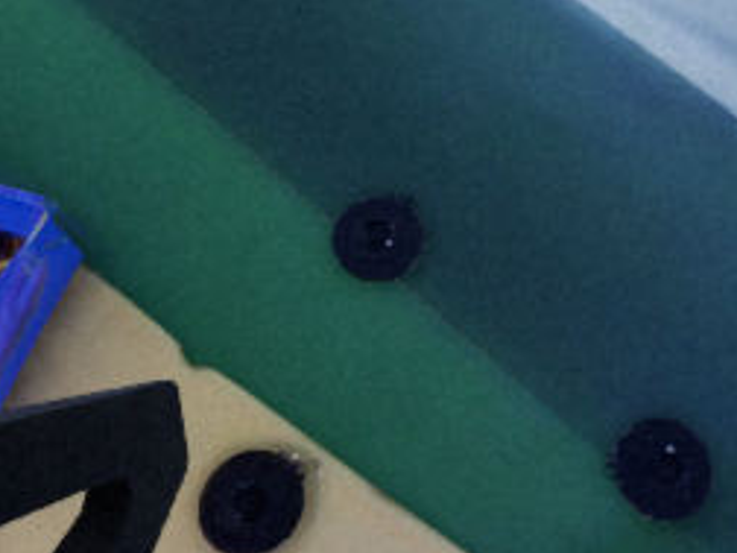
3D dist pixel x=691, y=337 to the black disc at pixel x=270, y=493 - 9.9 inches
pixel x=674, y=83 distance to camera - 18.0 inches
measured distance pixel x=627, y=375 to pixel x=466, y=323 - 3.9 inches
